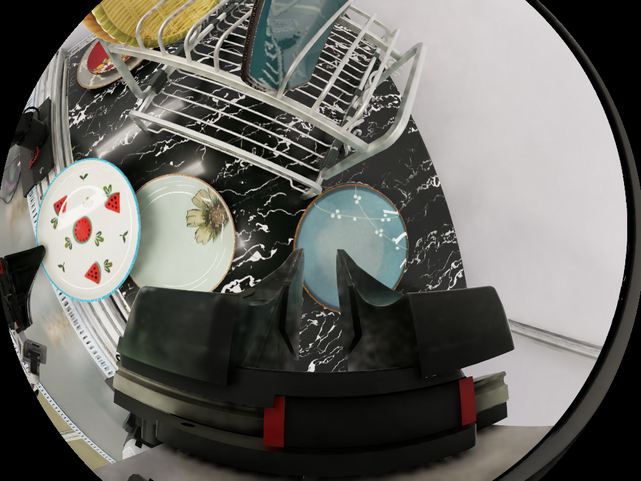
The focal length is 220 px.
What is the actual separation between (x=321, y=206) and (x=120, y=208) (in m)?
0.309

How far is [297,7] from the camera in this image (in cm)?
9.7

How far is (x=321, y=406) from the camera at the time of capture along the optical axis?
2.4 centimetres

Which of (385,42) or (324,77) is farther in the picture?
(324,77)

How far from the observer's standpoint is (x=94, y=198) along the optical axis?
0.201m

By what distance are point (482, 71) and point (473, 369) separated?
64.9 cm

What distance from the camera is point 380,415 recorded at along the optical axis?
0.075 ft

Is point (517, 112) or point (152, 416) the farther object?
point (517, 112)

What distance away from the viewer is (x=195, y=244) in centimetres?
30.9

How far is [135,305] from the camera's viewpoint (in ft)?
0.092

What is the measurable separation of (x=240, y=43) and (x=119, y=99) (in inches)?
10.27

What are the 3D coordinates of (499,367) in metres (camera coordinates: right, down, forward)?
(0.430, 0.307, 0.353)

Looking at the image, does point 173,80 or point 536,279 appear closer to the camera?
point 173,80

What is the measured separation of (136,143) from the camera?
0.264 m

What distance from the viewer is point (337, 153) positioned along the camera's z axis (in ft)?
0.964

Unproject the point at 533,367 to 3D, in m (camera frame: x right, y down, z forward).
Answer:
(0.492, 0.293, 0.285)

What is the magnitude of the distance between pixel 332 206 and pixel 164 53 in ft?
1.009

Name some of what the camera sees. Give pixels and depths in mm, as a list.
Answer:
- silver metal dish rack (295,107): 153 mm
- white watermelon plate (86,243): 195 mm
